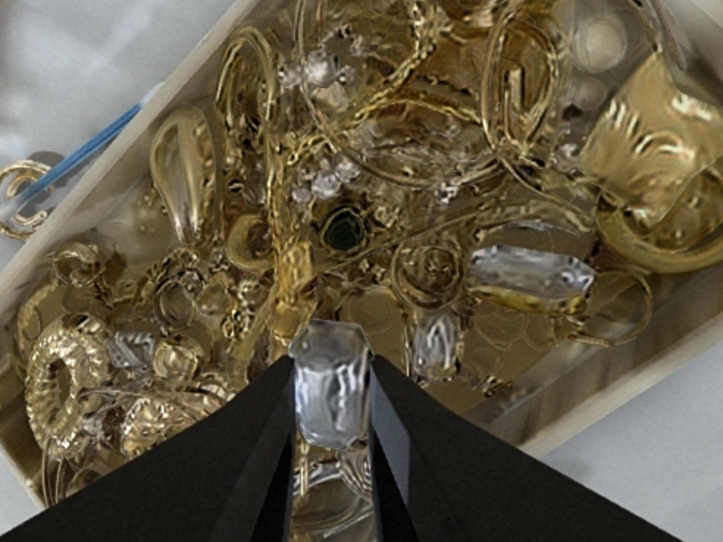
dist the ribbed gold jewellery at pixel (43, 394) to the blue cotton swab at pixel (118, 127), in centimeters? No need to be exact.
8 cm
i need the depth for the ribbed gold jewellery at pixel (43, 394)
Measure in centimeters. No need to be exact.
15 cm
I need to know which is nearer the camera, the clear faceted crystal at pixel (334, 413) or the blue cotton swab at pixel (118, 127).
the clear faceted crystal
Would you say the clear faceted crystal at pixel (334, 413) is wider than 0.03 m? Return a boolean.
false
